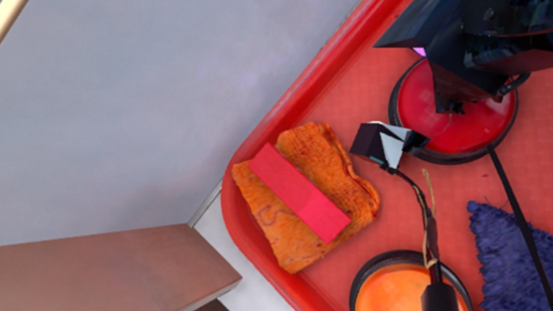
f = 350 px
**Question:** camera to the point at 287,233 distance pls
**Answer:** about 0.269 meters

**Question:** camera to the red block at 278,175 distance pls
**Answer:** about 0.258 meters

**Question:** camera to the point at 242,274 distance pls
**Answer:** about 0.304 meters

